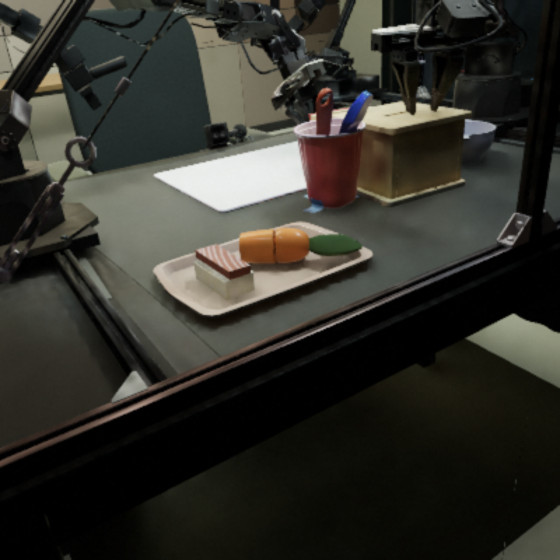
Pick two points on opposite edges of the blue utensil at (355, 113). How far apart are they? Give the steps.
Real size ≈ 5.8 cm
Edge pixels: (346, 132), (367, 91)
Size in the image = √((367 - 346)² + (132 - 91)²) = 46 px
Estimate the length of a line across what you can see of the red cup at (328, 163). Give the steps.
Real size ≈ 8.1 cm
Edge pixels: (302, 167), (361, 160)
Size in the image = √((361 - 302)² + (167 - 160)²) = 59 px
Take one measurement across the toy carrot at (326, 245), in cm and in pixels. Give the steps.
Real size ≈ 9.6 cm
Edge pixels: (276, 245), (362, 245)
Size in the image = 362 - 276 = 86 px
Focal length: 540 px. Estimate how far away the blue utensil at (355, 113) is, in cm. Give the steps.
Distance from the camera = focal length · real size / size in the image = 540 · 5.8 / 46 = 68.1 cm
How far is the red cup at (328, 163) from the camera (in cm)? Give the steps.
Distance from the camera = focal length · real size / size in the image = 540 · 8.1 / 59 = 74.1 cm
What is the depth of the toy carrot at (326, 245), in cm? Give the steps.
Distance from the camera = focal length · real size / size in the image = 540 · 9.6 / 86 = 60.3 cm
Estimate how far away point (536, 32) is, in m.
1.175
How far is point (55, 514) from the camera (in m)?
0.409
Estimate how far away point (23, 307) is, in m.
0.589
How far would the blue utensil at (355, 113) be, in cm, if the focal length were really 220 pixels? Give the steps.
Distance from the camera = focal length · real size / size in the image = 220 · 5.8 / 46 = 27.7 cm
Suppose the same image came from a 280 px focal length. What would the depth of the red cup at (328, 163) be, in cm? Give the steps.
Distance from the camera = focal length · real size / size in the image = 280 · 8.1 / 59 = 38.4 cm
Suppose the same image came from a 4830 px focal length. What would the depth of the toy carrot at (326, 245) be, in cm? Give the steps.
Distance from the camera = focal length · real size / size in the image = 4830 · 9.6 / 86 = 539.2 cm
